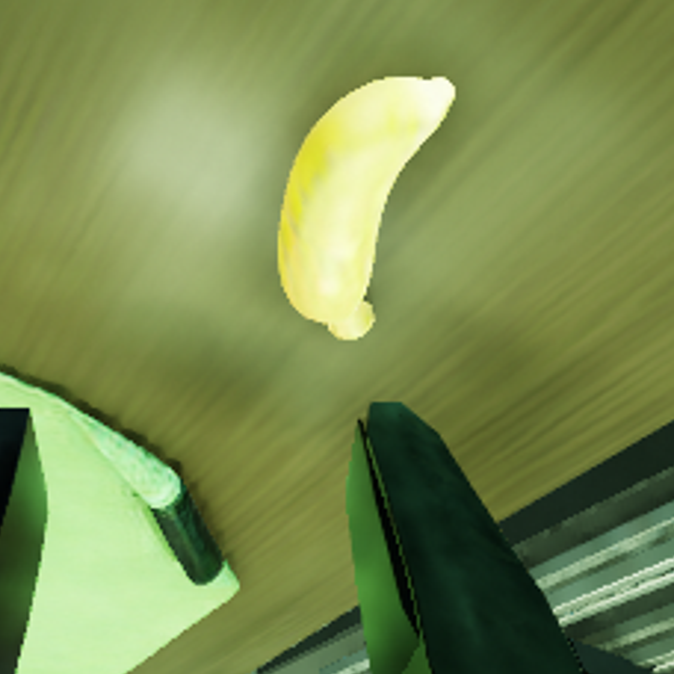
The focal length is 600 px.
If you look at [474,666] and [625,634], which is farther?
[625,634]

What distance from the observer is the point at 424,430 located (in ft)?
0.338

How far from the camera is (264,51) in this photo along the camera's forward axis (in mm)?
106

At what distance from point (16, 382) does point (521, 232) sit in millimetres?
134

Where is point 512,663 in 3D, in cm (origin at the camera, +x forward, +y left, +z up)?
(7.9, -1.7, -3.4)

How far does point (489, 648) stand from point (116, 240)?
0.333 feet

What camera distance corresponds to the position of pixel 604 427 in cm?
20.3

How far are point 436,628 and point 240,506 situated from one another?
145mm

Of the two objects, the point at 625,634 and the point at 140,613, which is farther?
the point at 625,634

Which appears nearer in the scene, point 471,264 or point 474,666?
point 474,666

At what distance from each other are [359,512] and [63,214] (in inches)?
3.38

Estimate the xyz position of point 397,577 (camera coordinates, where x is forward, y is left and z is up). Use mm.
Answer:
(85, -6, -29)

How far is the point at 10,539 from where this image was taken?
0.083m

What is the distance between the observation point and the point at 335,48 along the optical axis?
0.108m

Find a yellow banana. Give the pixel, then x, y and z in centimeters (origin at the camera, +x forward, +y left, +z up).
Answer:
(317, 270), at (12.0, 0.5, 1.4)

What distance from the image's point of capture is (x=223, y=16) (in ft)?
0.327

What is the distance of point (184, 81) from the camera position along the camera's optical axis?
10.7 cm

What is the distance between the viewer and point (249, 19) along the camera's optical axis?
0.332ft
